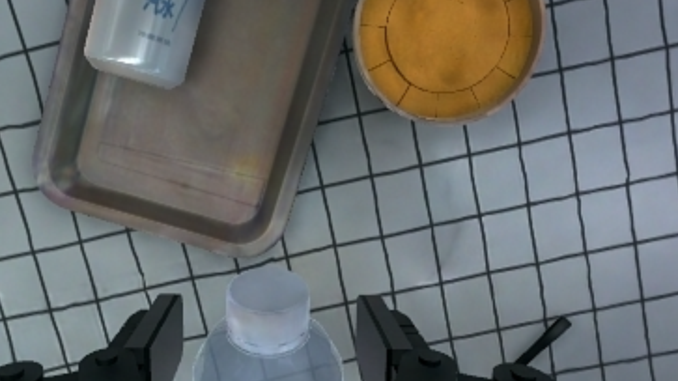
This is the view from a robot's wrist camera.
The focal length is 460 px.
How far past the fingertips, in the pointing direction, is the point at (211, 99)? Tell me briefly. Looks like 19.6cm.
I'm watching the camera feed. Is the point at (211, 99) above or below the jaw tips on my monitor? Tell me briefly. In the camera image, the point at (211, 99) is above the jaw tips.
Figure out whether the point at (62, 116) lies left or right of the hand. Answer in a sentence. I'm going with left.
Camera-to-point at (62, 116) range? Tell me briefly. Around 32.1cm.
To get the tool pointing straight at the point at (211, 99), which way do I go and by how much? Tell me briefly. Roughly 4.3cm left and 7.7cm up.
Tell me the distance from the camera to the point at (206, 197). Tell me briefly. About 34.0cm.
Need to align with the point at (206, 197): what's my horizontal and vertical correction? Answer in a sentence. Correction is 4.9cm left and 0.6cm up.
